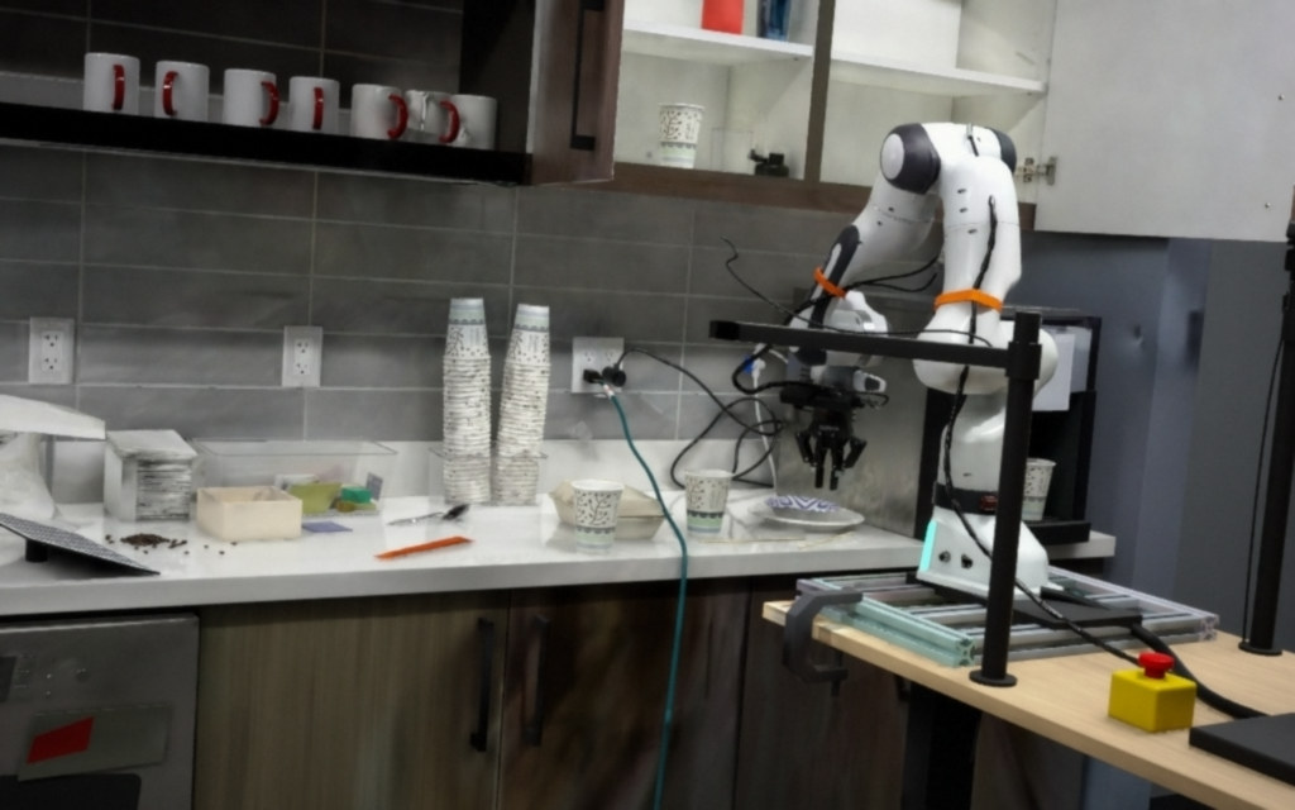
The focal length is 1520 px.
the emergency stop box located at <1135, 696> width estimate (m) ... 0.09
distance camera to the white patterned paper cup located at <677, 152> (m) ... 2.81
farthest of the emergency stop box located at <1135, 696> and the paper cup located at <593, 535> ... paper cup
